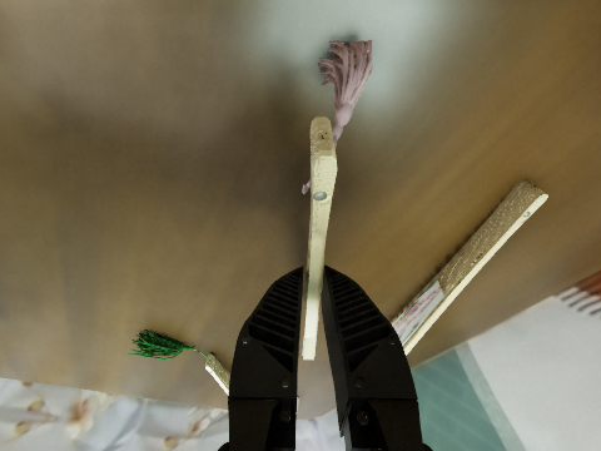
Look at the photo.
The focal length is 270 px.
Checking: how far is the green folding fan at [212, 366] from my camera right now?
Close to 348 millimetres.
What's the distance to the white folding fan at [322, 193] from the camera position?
Estimated at 84 millimetres.
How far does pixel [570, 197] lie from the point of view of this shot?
Maybe 197 millimetres.
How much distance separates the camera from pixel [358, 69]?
Roughly 106 millimetres from the viewpoint.
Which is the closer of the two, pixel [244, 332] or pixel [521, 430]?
Going with pixel [244, 332].
